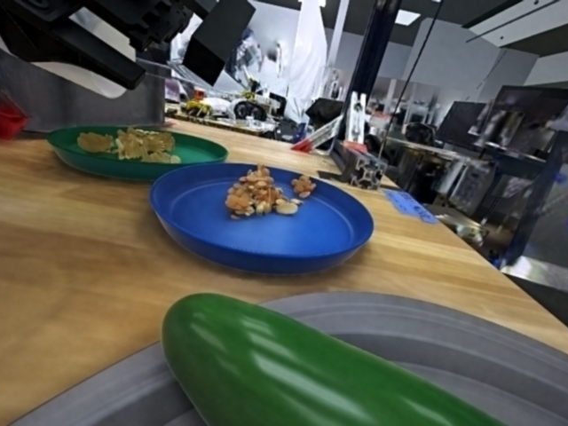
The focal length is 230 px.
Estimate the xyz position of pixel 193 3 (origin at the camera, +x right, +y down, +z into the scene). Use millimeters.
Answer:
(-66, -152, 169)

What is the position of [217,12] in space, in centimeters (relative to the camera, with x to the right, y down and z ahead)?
(-5.0, -15.2, 17.7)

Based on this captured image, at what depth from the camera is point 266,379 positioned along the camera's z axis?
53 mm

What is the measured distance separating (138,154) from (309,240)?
0.231 meters

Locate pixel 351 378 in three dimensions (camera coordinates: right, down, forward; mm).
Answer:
(16, 39, 54)

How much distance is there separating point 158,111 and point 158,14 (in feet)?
1.156

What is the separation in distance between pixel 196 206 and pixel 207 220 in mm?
27

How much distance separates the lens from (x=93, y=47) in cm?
16.9

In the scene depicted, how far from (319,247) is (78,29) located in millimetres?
234

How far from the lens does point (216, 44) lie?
0.166 metres

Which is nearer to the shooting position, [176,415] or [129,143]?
[176,415]

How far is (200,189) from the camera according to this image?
23.6cm

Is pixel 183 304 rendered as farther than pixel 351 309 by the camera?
No

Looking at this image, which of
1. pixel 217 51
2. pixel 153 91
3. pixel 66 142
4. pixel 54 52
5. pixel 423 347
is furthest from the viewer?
pixel 153 91

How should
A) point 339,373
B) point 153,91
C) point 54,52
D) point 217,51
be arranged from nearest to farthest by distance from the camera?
point 339,373 < point 217,51 < point 54,52 < point 153,91

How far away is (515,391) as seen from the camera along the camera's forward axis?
0.096 meters

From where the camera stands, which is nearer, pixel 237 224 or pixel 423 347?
pixel 423 347

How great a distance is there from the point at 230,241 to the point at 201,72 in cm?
13.0

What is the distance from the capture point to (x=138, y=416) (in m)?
0.068

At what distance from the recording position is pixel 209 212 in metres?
0.196

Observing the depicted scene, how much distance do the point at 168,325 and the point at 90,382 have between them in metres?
0.028

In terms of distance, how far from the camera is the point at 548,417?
0.295ft

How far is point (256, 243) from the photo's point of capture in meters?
0.166
